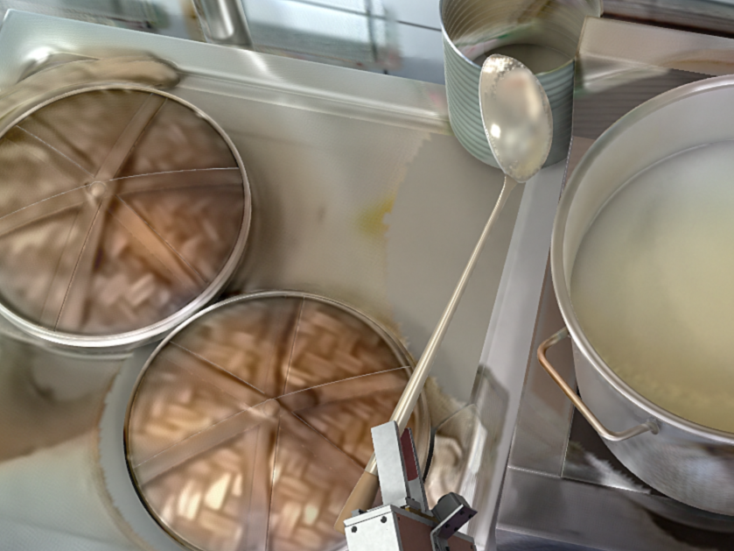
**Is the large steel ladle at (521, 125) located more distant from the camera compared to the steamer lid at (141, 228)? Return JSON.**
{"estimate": false}

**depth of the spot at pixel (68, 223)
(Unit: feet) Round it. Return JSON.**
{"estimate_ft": 7}

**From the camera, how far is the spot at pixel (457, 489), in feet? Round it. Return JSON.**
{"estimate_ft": 7}

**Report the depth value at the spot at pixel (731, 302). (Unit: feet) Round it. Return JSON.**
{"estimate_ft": 7}

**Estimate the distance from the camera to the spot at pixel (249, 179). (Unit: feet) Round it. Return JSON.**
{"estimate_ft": 8}

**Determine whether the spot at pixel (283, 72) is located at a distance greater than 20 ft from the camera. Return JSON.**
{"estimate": false}

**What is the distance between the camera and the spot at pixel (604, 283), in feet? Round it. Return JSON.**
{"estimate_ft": 7}

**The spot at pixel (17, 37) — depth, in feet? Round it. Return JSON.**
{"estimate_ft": 8}

